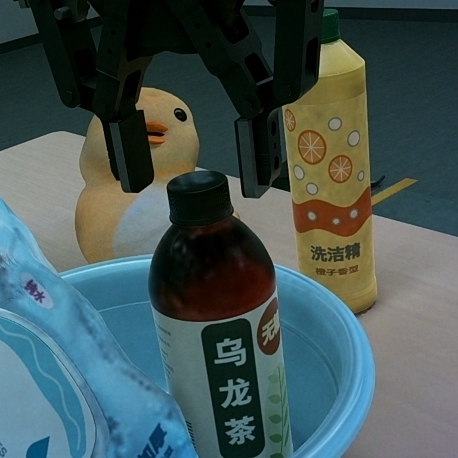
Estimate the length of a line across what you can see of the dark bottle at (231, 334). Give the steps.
Real span ≈ 6.2 cm
Edges: (158, 342), (280, 329)
Span in the image = √((280 − 158)² + (342 − 329)²) = 123 px
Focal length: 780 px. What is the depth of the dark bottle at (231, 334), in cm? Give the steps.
Distance = focal length × real span ÷ span in the image = 780 × 6.2 ÷ 123 = 39.3 cm
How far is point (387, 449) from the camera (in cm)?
46.6
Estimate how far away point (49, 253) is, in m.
0.800
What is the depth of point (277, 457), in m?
0.417
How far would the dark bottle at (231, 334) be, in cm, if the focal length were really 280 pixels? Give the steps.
Distance = focal length × real span ÷ span in the image = 280 × 6.2 ÷ 123 = 14.1 cm
